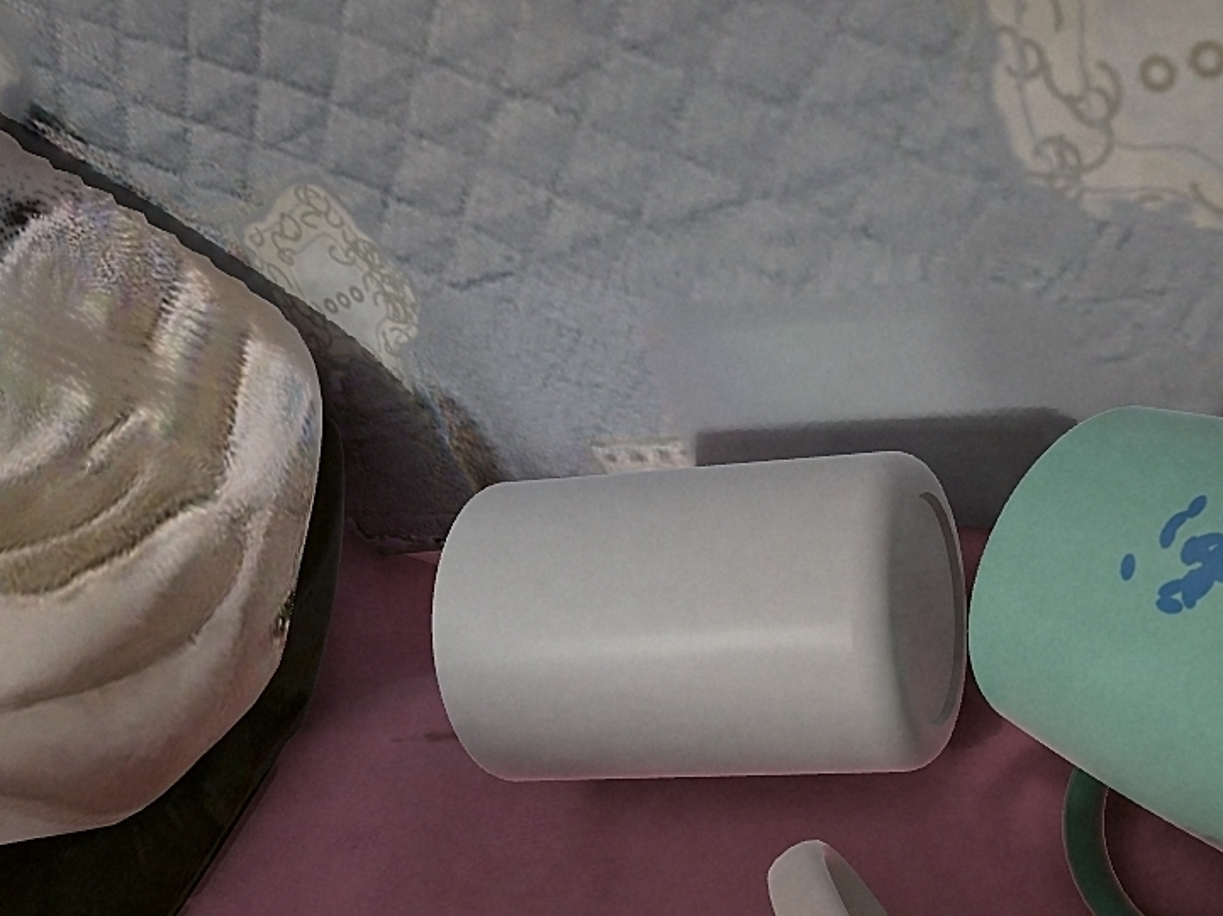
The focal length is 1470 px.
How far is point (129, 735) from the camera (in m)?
0.437
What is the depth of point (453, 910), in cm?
42.3
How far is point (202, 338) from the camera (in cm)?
48.0
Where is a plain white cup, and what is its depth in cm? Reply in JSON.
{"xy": [865, 667], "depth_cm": 31.0}
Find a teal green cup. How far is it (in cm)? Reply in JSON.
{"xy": [1217, 533], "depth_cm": 25.7}
